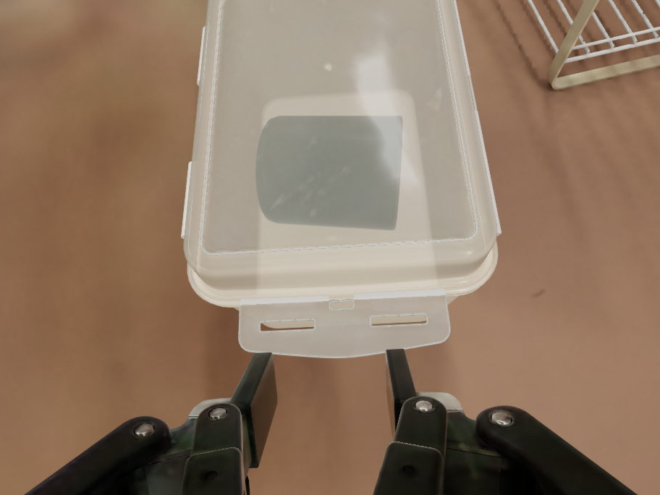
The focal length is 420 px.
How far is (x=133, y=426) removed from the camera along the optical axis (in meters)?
0.110

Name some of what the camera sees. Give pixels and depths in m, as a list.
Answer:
- plastic storage box (323, 80): 0.208 m

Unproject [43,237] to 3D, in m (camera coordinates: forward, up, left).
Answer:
(0.345, 0.008, 0.233)

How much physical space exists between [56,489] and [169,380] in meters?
0.218

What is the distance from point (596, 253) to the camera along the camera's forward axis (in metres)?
0.306

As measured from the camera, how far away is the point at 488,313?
297 mm

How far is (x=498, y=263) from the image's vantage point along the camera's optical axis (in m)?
0.309

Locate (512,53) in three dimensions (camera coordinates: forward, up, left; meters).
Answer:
(0.376, 0.173, -0.163)

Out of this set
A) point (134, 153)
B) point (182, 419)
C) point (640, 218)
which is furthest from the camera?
point (134, 153)

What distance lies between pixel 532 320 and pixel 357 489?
0.162 meters

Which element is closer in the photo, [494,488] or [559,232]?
[494,488]

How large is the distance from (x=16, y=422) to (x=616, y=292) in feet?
1.404

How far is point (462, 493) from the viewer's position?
10.5 centimetres

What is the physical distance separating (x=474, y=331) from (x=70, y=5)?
1.661 ft

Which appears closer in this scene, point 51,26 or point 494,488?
point 494,488

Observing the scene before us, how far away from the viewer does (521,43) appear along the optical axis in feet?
1.245

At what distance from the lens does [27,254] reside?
1.116 ft

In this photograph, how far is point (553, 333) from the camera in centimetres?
28.9
